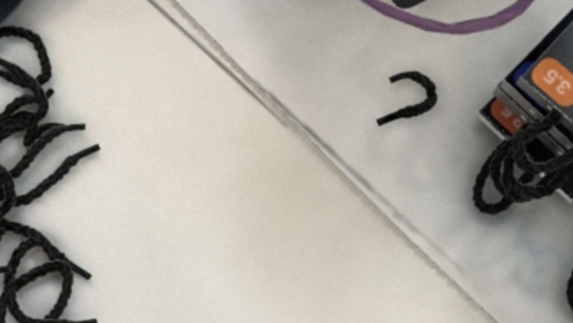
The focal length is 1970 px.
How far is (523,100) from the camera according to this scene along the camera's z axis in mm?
1024

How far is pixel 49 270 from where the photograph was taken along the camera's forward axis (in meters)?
1.056

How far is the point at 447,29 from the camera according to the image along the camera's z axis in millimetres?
902

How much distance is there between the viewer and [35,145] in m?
1.071

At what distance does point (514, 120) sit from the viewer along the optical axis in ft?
3.487
